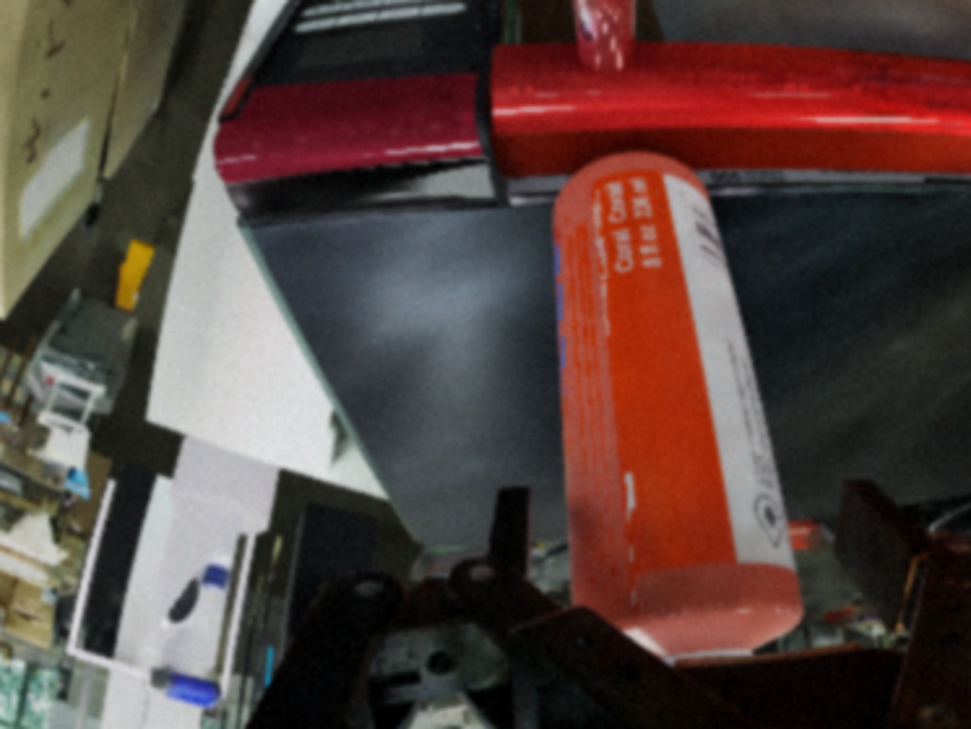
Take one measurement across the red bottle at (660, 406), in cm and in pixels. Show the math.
Real size ≈ 4.8 cm
Opposite edges: (562, 426), (757, 387)
Size in pixels = √((757 - 562)² + (426 - 387)²) = 199 px
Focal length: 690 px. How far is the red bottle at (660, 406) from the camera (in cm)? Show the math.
Distance = focal length · real size / size in pixels = 690 · 4.8 / 199 = 16.6 cm
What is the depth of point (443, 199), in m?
0.22
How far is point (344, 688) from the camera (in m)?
0.08
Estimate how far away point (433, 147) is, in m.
0.20
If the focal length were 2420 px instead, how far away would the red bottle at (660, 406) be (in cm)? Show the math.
Distance = focal length · real size / size in pixels = 2420 · 4.8 / 199 = 58.4 cm
